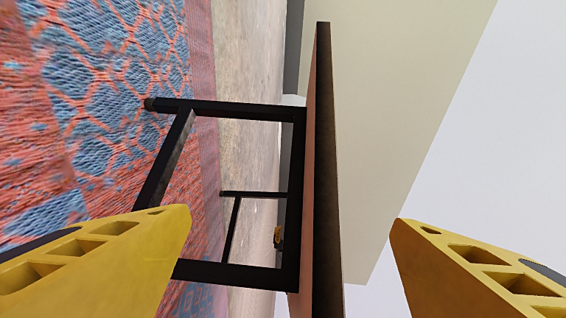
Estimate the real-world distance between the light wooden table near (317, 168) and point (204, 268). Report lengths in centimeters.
It's about 17.1 cm.
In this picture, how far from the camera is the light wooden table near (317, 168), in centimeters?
It's roughly 15.9 cm from the lens.
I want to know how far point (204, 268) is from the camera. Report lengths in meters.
Close to 0.219 m.
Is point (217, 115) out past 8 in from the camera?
Yes
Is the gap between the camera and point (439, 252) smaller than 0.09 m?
Yes
